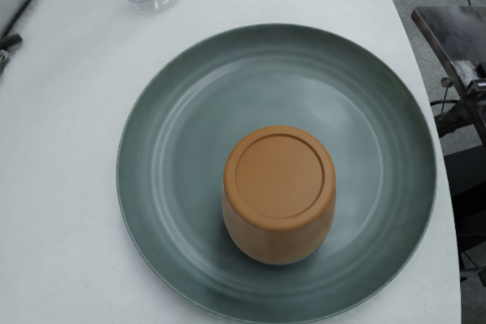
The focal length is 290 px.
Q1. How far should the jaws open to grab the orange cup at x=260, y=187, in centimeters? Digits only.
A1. 5.1

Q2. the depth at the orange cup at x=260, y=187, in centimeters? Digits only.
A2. 12.9

